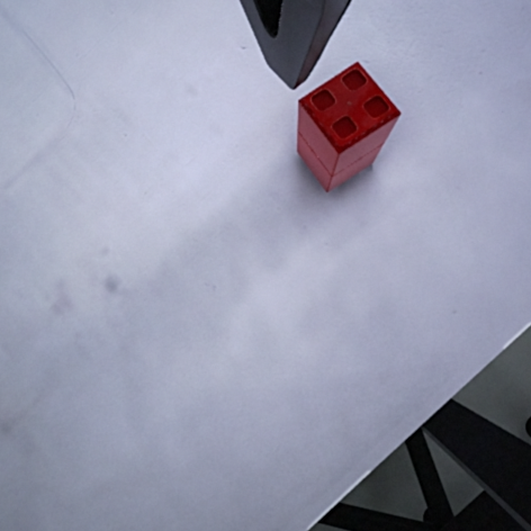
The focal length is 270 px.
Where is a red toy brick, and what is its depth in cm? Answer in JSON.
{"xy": [321, 170], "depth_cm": 13.7}
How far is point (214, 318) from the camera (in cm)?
14.7
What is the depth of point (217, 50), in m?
0.169
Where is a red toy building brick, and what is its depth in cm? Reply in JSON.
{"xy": [347, 107], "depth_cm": 11.1}
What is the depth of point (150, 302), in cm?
15.2
